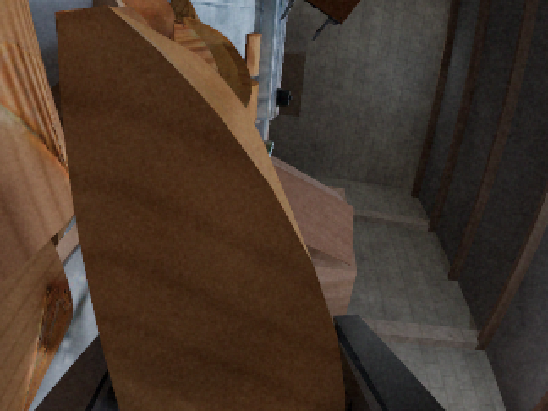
The wooden block near (200, 406) is at a depth of 4.3 cm.
Relative to the camera, the spot at pixel (21, 286) sits at a depth of 15.3 cm.
Measured from the camera, the spot at pixel (273, 26) is 102.0 cm away.
Out of the spot at pixel (38, 308) and the spot at pixel (279, 95), the one further from the camera is the spot at pixel (279, 95).
Weighing the spot at pixel (227, 41) against the spot at pixel (4, 191) for camera distance, the nearer is the spot at pixel (4, 191).
The spot at pixel (32, 220) sits 12.7 cm from the camera.
The estimated distance from the spot at pixel (32, 220) to the wooden block near (200, 406) is 11.4 cm.
